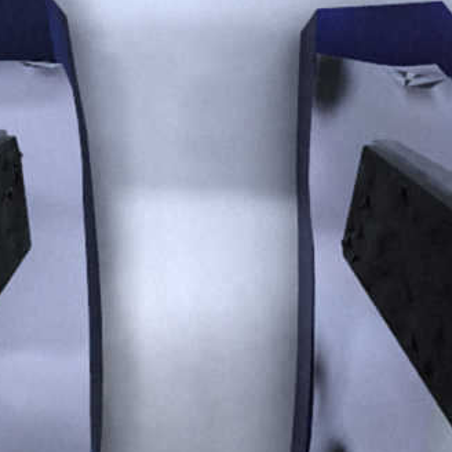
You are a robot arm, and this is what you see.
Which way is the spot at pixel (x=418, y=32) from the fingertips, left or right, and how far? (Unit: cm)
right by 6.1 cm
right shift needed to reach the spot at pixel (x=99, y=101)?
no
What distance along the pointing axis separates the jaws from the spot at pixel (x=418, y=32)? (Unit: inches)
2.1 in
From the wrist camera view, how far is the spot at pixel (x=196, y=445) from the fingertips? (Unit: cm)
10.8 cm
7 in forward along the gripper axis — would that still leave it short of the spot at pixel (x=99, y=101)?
no
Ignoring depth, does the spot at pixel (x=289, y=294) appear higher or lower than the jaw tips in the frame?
lower
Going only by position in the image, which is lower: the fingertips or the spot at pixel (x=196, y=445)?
the spot at pixel (x=196, y=445)
